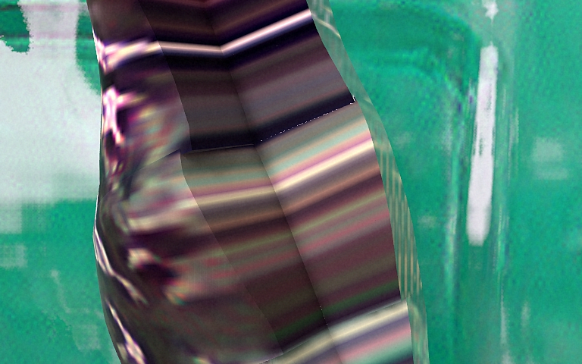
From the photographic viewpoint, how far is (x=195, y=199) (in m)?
0.094

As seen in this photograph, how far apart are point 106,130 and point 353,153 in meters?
0.043

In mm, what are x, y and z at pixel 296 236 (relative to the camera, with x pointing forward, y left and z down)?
(108, -1, 10)

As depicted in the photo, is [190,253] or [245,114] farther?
[245,114]

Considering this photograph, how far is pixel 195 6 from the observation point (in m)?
0.115

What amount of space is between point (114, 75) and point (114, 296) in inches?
1.54

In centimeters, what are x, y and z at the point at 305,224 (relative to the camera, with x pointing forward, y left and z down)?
(10.7, -0.3, 0.8)

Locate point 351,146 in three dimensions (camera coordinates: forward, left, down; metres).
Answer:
(0.106, -0.011, -0.006)

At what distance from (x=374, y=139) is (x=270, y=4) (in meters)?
0.033

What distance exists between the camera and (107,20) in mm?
101

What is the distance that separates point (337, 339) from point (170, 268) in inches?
1.27

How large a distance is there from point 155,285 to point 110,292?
0.015 meters

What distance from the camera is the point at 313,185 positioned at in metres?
0.107

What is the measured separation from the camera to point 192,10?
0.372 feet

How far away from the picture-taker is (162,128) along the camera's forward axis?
96 millimetres

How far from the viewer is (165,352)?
0.102m

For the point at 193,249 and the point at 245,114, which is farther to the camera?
the point at 245,114

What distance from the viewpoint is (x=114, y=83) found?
0.329 ft

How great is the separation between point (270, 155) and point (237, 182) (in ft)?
0.036

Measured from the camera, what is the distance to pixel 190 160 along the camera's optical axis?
3.80 inches
